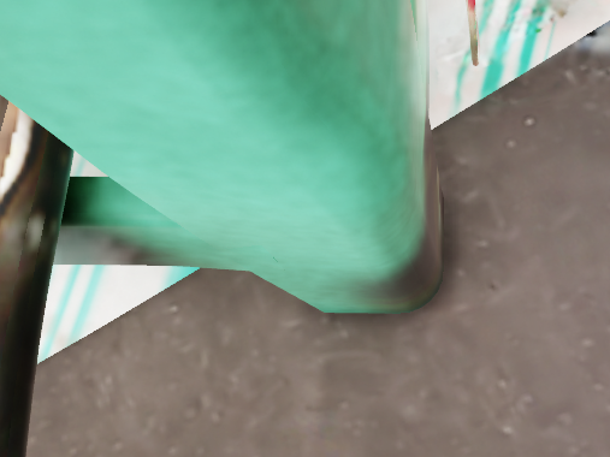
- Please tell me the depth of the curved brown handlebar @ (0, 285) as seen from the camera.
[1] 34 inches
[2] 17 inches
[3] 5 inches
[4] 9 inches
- 4
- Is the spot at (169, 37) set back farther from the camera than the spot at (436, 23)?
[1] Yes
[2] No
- 2
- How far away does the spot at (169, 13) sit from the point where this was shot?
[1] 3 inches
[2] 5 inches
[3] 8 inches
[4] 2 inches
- 2
